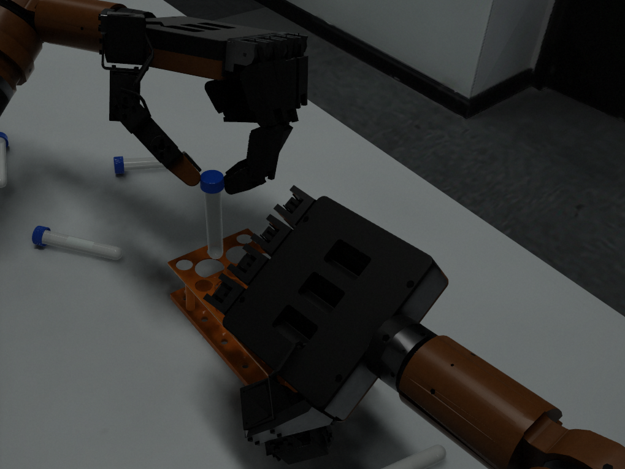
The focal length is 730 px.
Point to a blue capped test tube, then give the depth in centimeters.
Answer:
(98, 247), 80.0 centimeters

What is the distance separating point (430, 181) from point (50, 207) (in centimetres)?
156.4

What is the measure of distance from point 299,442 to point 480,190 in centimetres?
186.1

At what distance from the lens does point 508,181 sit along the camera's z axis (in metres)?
2.305

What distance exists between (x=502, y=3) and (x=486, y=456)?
222.1 centimetres

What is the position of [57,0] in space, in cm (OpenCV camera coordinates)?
(-25.3, -23.2, 72.1)

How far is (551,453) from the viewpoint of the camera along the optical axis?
378 mm

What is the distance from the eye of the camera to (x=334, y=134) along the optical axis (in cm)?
104.4

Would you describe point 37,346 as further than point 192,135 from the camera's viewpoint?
No

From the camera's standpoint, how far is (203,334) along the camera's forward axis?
0.730m

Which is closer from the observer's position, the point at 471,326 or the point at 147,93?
the point at 471,326

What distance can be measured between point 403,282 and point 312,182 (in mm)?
482

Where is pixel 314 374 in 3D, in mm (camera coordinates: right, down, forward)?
(2, 93, 482)

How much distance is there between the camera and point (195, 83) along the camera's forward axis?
1.123 meters

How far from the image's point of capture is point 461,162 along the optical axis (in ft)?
7.756

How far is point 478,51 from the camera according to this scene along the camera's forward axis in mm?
2449

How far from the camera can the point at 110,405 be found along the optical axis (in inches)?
26.05

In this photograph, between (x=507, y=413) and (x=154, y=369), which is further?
(x=154, y=369)
